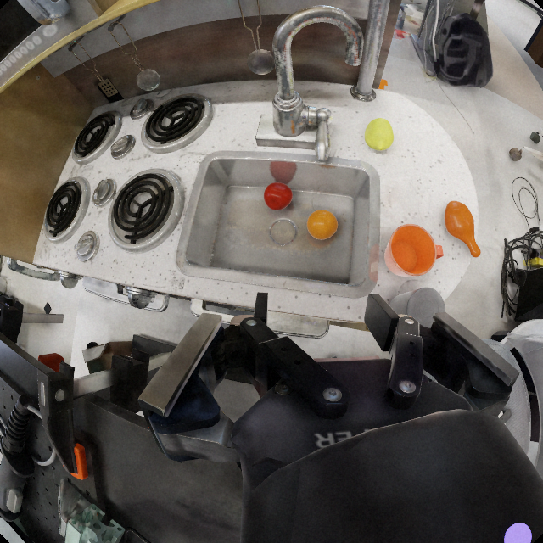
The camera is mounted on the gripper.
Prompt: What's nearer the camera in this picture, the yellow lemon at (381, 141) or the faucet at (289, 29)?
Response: The faucet is closest.

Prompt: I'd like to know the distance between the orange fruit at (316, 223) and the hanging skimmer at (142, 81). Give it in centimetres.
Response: It comes to 37.7 cm.

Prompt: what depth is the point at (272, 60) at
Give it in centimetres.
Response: The depth is 28.2 cm.

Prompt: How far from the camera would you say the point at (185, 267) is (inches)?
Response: It's 12.6 in away.

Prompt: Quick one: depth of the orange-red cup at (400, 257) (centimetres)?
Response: Depth: 28.7 cm.

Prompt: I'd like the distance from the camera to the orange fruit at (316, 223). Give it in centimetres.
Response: I'd estimate 33.9 cm.

